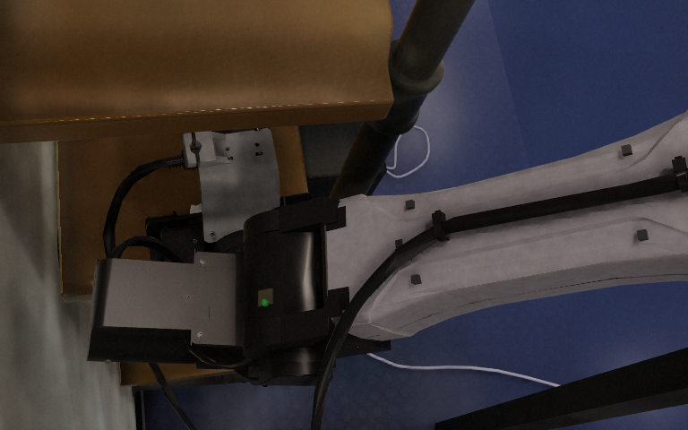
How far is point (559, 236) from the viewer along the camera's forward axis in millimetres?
288

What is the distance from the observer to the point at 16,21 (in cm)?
35.9

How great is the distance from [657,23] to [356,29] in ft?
6.324

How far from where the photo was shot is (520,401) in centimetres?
115.4

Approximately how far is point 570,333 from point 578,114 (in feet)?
1.886

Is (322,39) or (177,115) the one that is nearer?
(177,115)

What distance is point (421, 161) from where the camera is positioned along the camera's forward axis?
69.81 inches

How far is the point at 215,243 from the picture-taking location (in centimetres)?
49.9

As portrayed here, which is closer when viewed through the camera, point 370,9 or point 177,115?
point 177,115

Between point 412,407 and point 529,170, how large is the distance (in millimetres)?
1332

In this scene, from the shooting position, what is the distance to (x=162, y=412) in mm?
1469

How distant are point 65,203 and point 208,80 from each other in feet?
0.967

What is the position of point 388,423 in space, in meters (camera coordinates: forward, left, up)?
(1.544, -0.092, -0.430)

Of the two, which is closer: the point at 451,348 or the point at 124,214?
the point at 124,214

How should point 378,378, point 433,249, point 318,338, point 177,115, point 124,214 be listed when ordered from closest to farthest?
point 433,249
point 318,338
point 177,115
point 124,214
point 378,378

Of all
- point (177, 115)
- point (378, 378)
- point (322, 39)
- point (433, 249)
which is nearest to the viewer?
point (433, 249)

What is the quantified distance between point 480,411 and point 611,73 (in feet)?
3.552

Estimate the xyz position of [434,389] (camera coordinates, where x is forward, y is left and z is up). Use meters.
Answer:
(1.588, -0.193, -0.370)

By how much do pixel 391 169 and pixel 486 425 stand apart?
0.683m

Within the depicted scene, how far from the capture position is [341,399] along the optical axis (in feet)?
5.064

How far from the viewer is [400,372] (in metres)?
1.587

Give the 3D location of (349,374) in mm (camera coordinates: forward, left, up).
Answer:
(1565, -12, -333)

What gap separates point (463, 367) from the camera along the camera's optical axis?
1605mm
